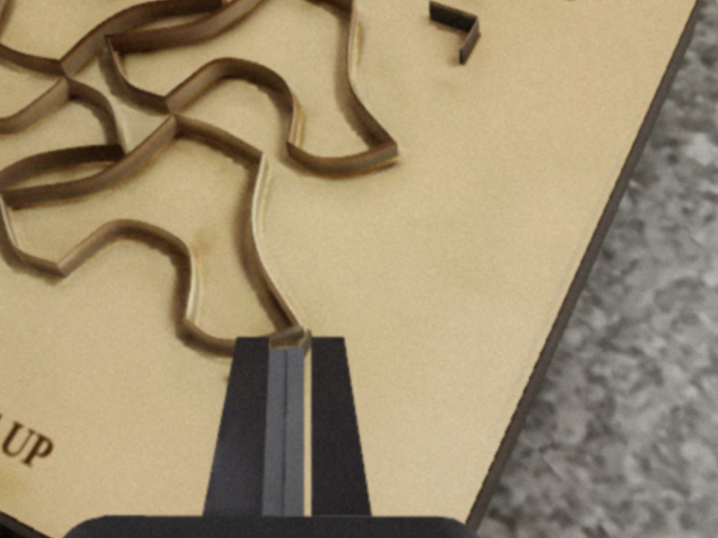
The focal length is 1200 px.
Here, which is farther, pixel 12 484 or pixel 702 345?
pixel 702 345

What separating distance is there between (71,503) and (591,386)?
0.333 feet

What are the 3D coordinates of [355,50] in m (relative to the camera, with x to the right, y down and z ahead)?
(-0.001, -0.047, 0.257)

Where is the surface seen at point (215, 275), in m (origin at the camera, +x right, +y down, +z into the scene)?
(-0.028, 0.001, 0.235)

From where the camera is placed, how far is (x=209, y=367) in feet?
0.741

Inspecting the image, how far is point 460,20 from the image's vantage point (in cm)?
25.5

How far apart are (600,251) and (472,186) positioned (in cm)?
3.4

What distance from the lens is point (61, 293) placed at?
236 mm

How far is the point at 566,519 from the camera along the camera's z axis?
9.00 inches

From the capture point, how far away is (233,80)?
0.840 ft

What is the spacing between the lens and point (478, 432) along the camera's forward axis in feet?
0.709

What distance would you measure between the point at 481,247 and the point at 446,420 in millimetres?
36

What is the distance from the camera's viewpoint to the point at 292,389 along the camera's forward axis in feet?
0.454

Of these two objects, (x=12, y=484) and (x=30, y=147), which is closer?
(x=12, y=484)

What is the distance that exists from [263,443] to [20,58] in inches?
6.20

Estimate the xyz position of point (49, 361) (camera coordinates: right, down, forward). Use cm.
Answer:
(-5.9, 1.8, 22.9)

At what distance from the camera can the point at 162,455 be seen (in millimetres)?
219

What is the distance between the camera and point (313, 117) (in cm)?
25.0

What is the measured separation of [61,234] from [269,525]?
0.612ft

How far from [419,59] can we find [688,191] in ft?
0.209
